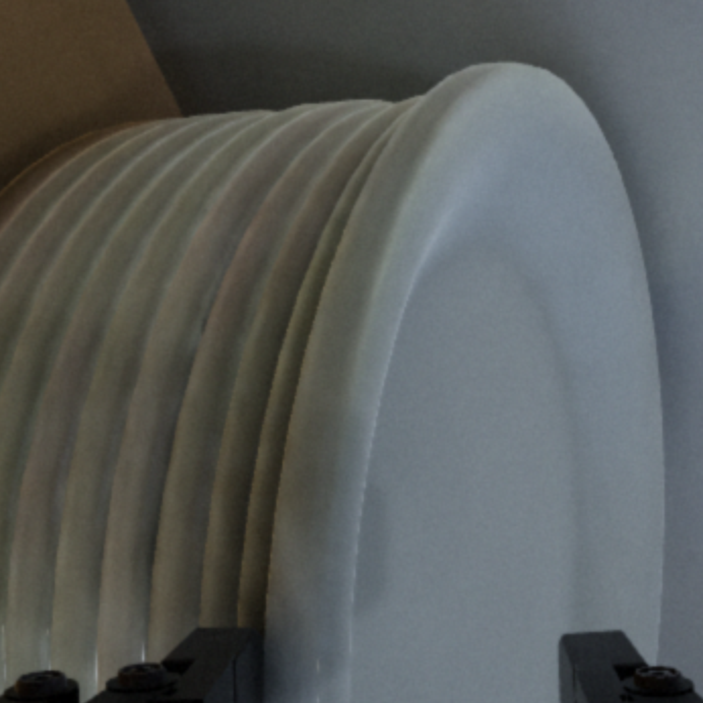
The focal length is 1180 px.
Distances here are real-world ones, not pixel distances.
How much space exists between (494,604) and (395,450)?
0.201ft

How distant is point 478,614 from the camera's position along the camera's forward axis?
0.234m

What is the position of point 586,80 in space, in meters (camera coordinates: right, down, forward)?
(0.055, -0.064, 0.277)

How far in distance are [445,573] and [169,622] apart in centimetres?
6.8

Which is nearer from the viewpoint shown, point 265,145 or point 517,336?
point 265,145

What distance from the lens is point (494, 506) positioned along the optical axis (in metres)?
0.243

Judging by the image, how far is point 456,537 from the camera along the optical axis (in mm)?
224

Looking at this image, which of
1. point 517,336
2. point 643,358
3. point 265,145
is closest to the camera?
point 265,145

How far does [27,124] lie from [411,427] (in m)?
0.112

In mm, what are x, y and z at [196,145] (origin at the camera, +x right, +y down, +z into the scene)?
(-28, -38, 222)

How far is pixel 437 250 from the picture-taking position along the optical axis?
0.211 m

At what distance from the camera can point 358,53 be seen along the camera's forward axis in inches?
11.56

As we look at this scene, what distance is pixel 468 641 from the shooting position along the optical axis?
0.230 meters

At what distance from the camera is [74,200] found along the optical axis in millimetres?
214

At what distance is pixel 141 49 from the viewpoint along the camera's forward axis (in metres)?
0.292

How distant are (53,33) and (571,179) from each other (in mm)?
116

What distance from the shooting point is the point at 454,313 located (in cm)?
22.2

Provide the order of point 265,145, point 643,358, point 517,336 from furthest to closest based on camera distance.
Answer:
1. point 643,358
2. point 517,336
3. point 265,145

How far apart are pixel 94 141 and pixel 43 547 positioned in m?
0.095

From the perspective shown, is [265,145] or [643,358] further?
[643,358]

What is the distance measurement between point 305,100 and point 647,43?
3.54 inches

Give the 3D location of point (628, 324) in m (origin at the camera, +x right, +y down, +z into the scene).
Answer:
(0.070, -0.007, 0.293)
